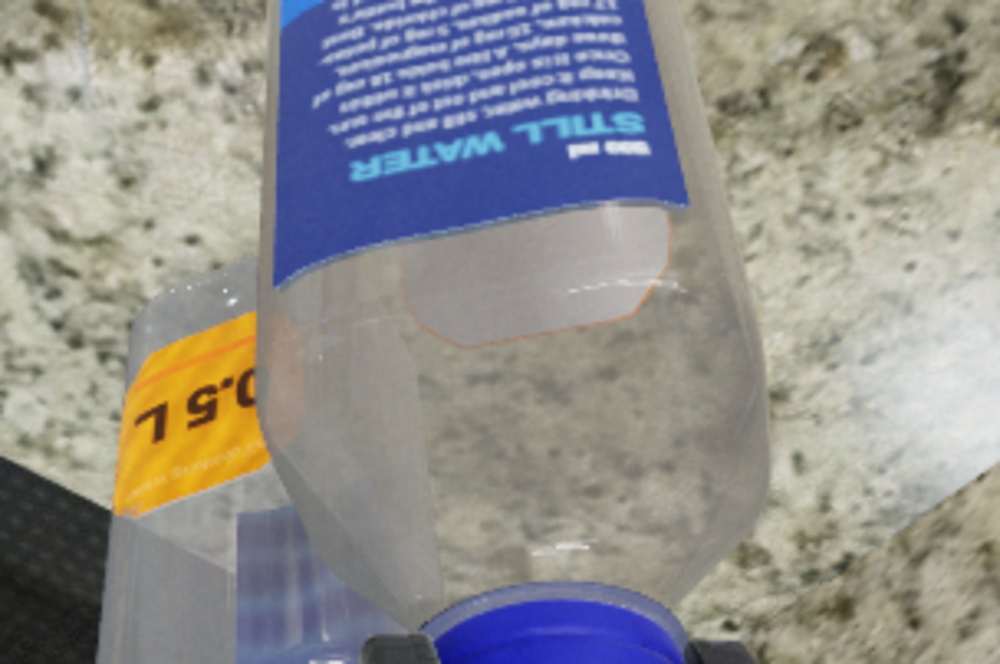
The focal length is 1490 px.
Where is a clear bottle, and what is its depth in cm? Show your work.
Location: (481, 34)
Endpoints: (259, 258), (743, 258)
Apparent size = 743 - 259 = 484 px
Actual size ~ 5.7 cm
Distance = focal length * actual size / apparent size = 1490 * 5.7 / 484 = 17.5 cm
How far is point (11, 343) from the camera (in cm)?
36.5
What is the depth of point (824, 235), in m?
0.356
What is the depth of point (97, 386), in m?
0.375
